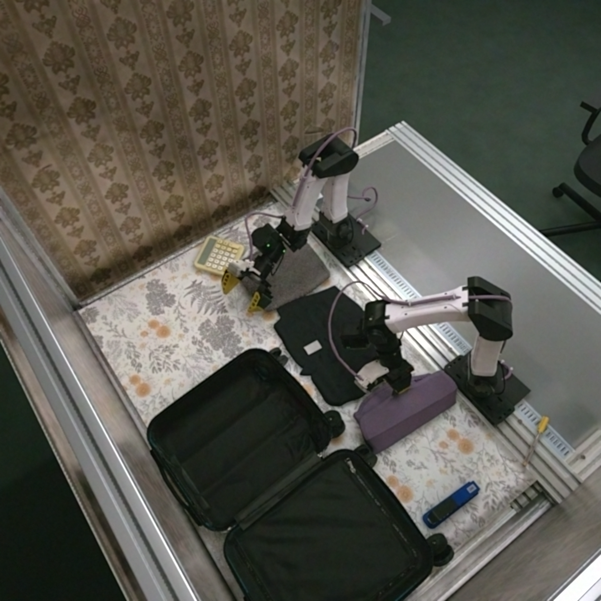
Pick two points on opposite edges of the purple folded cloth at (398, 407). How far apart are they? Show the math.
True span ≈ 26.8 cm
Opposite edges: (361, 432), (448, 375)
Apparent span = √((448 - 361)² + (432 - 375)²) = 104 px
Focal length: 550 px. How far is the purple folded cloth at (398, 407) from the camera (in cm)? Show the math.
Distance from the camera = focal length × true span / apparent span = 550 × 26.8 / 104 = 141.7 cm
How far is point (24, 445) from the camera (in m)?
2.204
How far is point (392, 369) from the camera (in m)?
1.306
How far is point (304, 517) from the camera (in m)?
1.216
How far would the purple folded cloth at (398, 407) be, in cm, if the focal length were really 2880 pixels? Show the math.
Distance from the camera = focal length × true span / apparent span = 2880 × 26.8 / 104 = 742.2 cm
